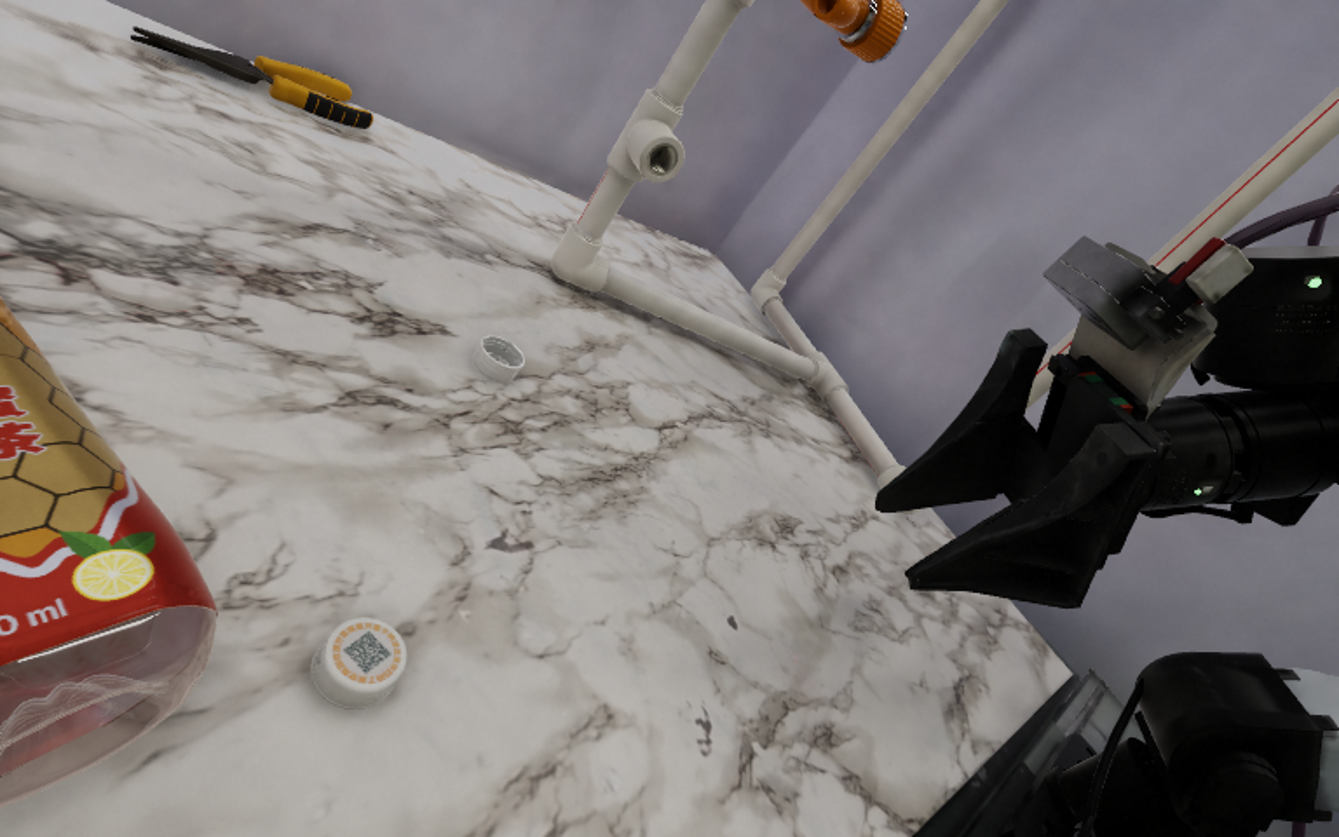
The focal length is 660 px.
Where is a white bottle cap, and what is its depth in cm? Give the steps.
Pixel: (354, 666)
Endpoints: (324, 640), (393, 687)
Size in pixels = sqrt((393 - 324)**2 + (687 - 640)**2) = 83 px
Actual size ~ 2.9 cm
Distance from the camera = focal length * actual size / size in pixels = 660 * 2.9 / 83 = 23.1 cm
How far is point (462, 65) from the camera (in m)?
0.662
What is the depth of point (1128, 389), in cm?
31.0
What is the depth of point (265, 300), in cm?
35.9
